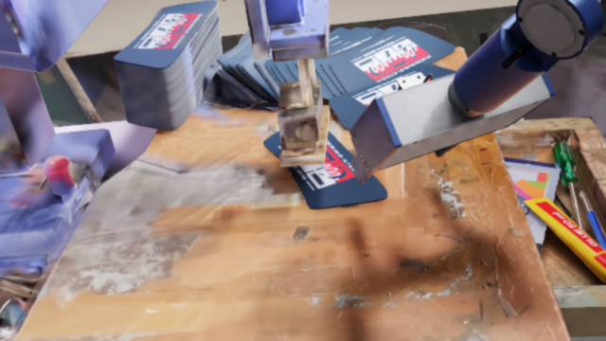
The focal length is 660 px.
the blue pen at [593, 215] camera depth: 80.8 centimetres
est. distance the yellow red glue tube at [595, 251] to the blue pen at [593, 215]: 9.1 centimetres
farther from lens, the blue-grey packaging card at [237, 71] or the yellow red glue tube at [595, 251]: The blue-grey packaging card
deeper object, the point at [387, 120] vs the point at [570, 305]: The point at [570, 305]
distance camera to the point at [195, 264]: 66.9 centimetres
